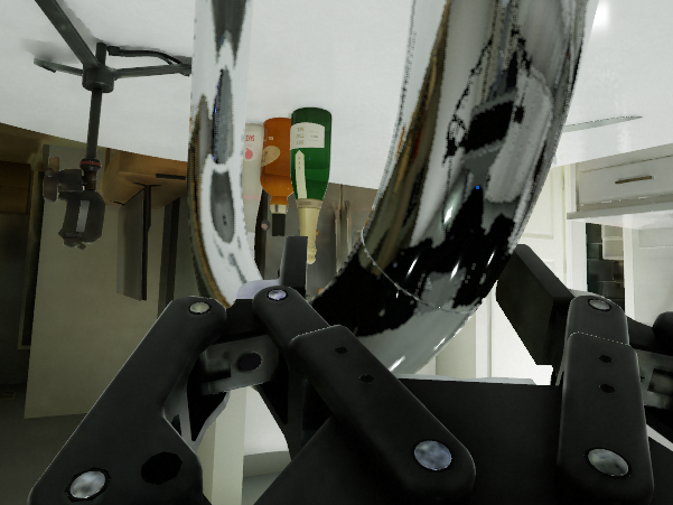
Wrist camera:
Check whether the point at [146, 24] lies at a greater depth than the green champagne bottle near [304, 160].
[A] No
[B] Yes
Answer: A
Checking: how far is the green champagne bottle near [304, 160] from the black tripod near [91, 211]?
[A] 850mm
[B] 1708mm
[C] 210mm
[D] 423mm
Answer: D
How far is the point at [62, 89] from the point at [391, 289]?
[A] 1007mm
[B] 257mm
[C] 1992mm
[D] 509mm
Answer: A
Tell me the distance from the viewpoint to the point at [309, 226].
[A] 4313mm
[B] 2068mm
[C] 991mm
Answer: C
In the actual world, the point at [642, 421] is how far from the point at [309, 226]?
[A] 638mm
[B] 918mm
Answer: B
